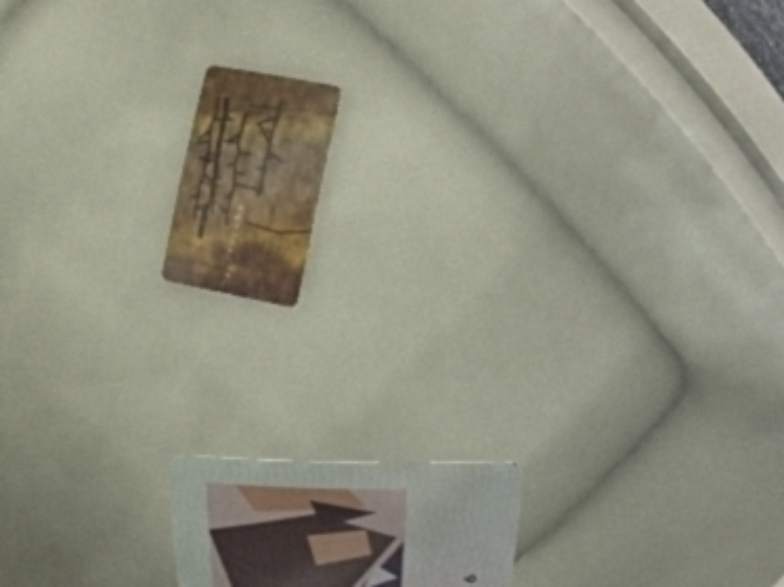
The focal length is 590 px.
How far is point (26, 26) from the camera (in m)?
0.21
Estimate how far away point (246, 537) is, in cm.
8.3
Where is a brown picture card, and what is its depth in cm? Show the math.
Position in the image: (265, 149)
Endpoints: (227, 293), (273, 75)
Size in pixels = √((273 − 227)² + (293 − 75)²) = 223 px
Actual size ≈ 8.5 cm
Distance from the camera = focal length × actual size ÷ size in pixels = 590 × 8.5 ÷ 223 = 22.5 cm
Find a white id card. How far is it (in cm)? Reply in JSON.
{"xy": [307, 583], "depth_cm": 8.4}
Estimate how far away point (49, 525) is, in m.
0.22
